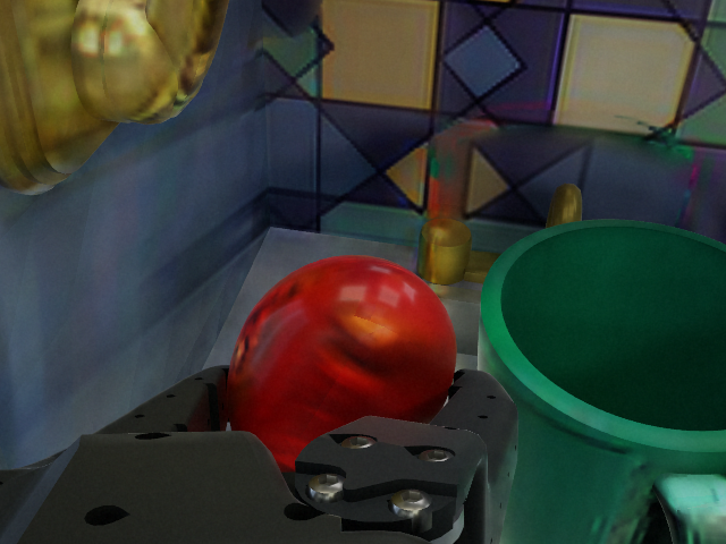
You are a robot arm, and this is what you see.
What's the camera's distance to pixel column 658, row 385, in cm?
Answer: 32.3 cm from the camera.
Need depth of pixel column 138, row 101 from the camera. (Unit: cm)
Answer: That's 20.3 cm.
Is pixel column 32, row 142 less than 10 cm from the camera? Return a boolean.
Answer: False
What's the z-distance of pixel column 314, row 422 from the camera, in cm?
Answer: Somewhere near 16.1 cm.
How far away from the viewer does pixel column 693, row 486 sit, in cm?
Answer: Somewhere near 22.3 cm.
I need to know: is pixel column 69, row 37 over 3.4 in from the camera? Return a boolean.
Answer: True
